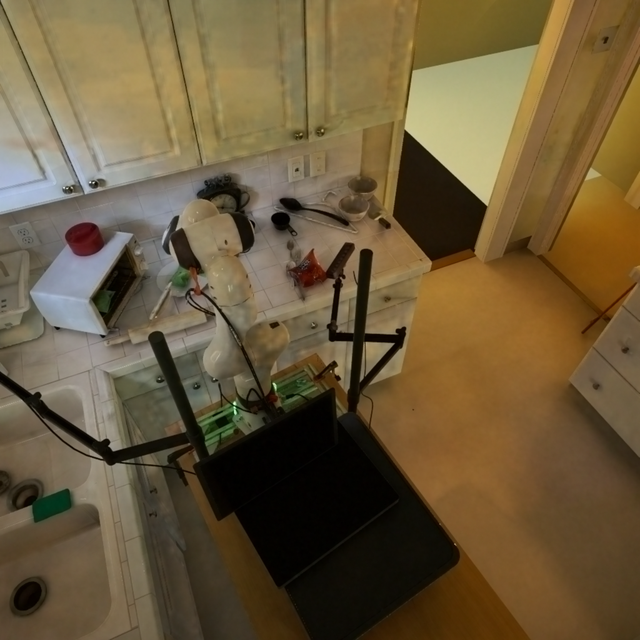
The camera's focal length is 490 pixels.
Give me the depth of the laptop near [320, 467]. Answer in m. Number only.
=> 1.3
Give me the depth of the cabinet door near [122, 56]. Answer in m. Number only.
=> 1.3
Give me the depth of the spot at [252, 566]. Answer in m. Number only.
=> 1.4
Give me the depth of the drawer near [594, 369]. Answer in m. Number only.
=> 2.4
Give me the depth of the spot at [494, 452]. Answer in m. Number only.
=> 2.5
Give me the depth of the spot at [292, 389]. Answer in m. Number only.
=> 1.8
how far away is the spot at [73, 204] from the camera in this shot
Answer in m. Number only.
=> 1.9
